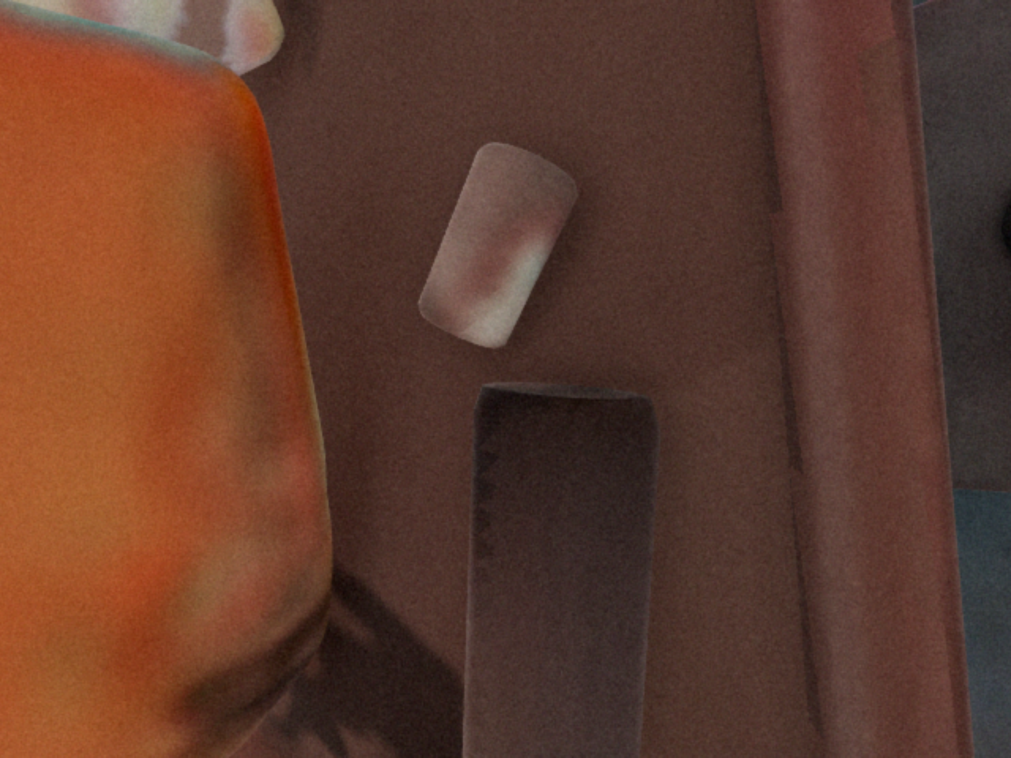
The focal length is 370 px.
Question: Measure the width of the short pale cylinder near (x=511, y=255) from the image.
A: 7.0 centimeters
B: 4.0 centimeters
C: 2.3 centimeters
Answer: C

Question: What's the distance from my viewpoint to the grey-brown cylinder near (x=566, y=578)?
A: 3.1 centimeters
B: 5.8 centimeters
C: 10.8 centimeters
Answer: B

